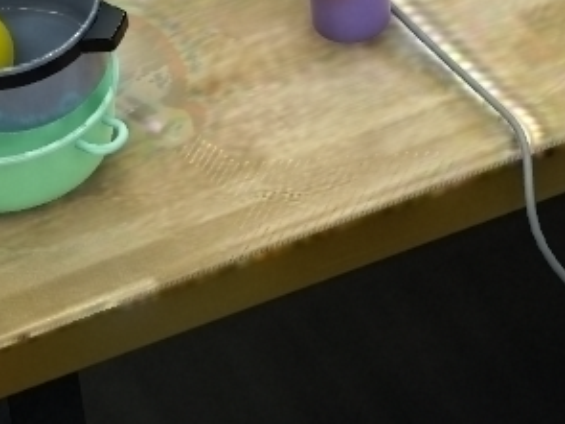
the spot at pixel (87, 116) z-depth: 3.0 m
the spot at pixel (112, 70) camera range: 2.9 m
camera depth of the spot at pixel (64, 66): 2.9 m
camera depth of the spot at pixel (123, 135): 2.9 m
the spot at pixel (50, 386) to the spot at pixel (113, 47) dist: 0.3 m
